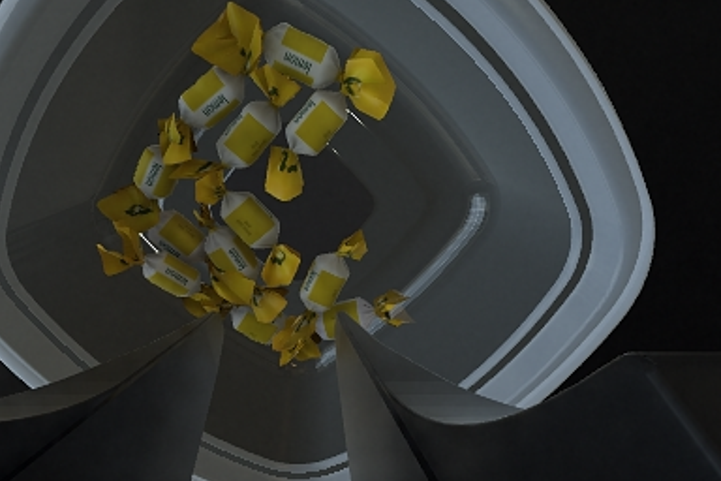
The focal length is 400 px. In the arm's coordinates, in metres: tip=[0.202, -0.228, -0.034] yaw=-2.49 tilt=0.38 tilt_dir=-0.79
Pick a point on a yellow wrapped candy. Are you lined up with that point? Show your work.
Yellow wrapped candy: at (335, 277)
Spot straight below the gripper: (287, 279)
Gap right in the image ≈ 0.019 m
Gap up in the image ≈ 0.000 m
Image right, in the arm's axes = (cos(yaw), sin(yaw)) = (cos(-2.49), sin(-2.49)) = (-0.795, -0.606)
Image up, in the arm's axes = (-sin(yaw), cos(yaw)) = (0.606, -0.795)
Move = gap right × image right + gap up × image up = 0.019 × (-0.795, -0.606) + 0.000 × (0.606, -0.795) = (-0.015, -0.012) m
New position = tip + move = (0.202, -0.228) + (-0.015, -0.012) = (0.187, -0.240) m
Distance to move = √((-0.015)² + (-0.012)²) = 0.019 m
Lined up (within 0.02 m)? 0.019 < 0.02, so yes
